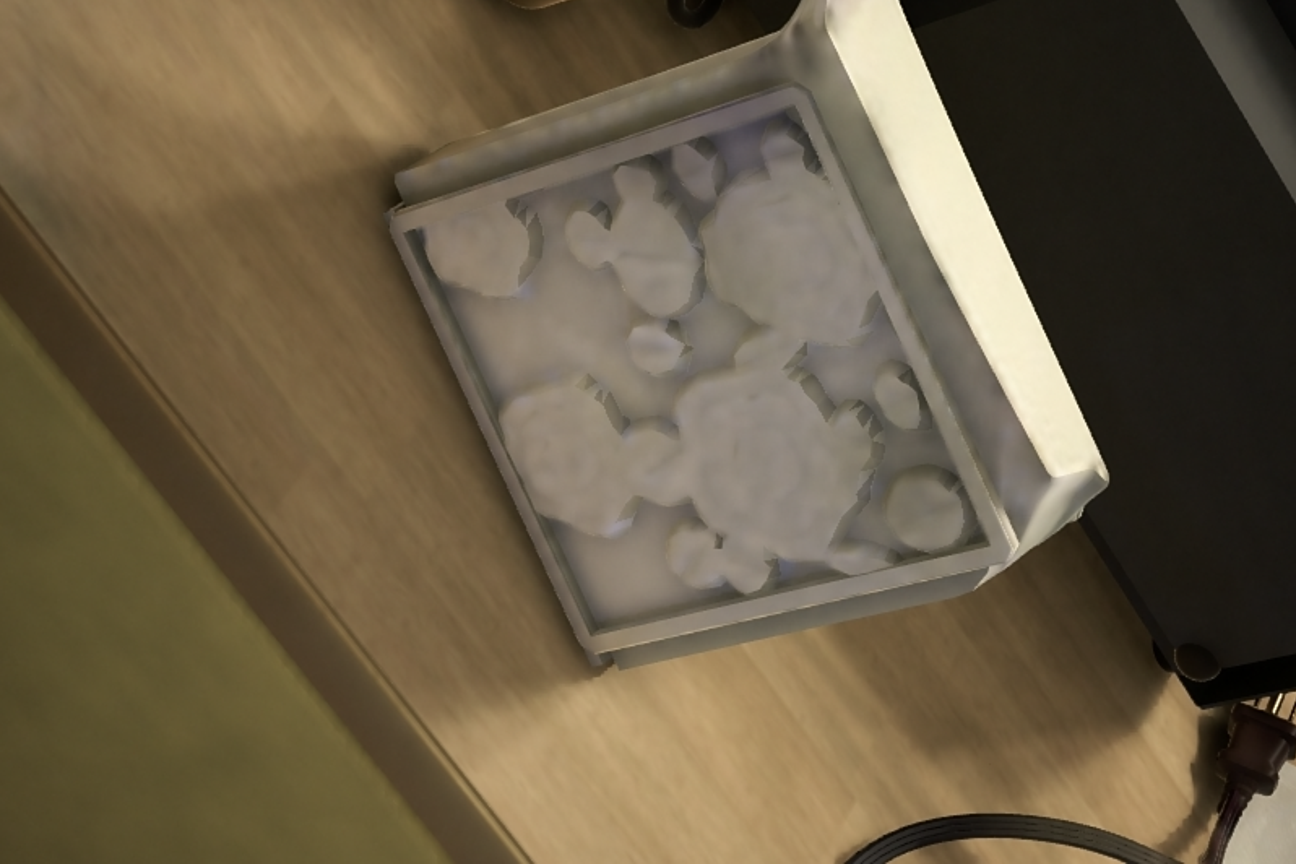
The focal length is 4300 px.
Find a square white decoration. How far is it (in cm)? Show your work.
Pixel: (718, 393)
Endpoints: (630, 83), (875, 613)
Apparent size = √((875 − 630)² + (613 − 83)²) = 584 px
Real size ≈ 15.9 cm
Depth = focal length × real size ÷ apparent size = 4300 × 15.9 ÷ 584 = 117.1 cm
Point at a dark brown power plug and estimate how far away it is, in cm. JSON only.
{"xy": [1257, 757], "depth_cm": 143.9}
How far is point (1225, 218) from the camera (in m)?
1.254
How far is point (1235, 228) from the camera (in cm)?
125.4
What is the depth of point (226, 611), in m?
1.174
